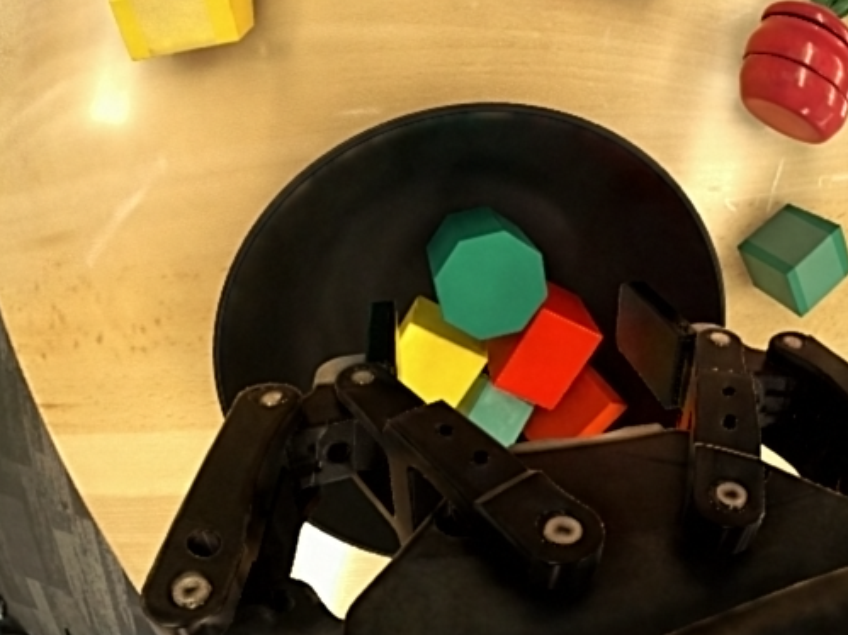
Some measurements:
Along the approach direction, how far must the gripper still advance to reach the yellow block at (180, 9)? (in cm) 2.7 centimetres
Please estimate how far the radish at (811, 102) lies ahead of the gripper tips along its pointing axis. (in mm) 15 millimetres
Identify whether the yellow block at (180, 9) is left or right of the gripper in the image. Left
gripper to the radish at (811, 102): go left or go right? Right
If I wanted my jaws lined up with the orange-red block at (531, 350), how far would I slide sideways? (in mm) 14 millimetres right
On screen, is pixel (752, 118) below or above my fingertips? Above
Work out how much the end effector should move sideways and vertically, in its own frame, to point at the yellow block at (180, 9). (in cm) 10.0 centimetres left and 9.7 centimetres up
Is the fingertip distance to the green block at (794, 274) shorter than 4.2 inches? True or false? False
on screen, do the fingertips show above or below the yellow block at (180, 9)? Below
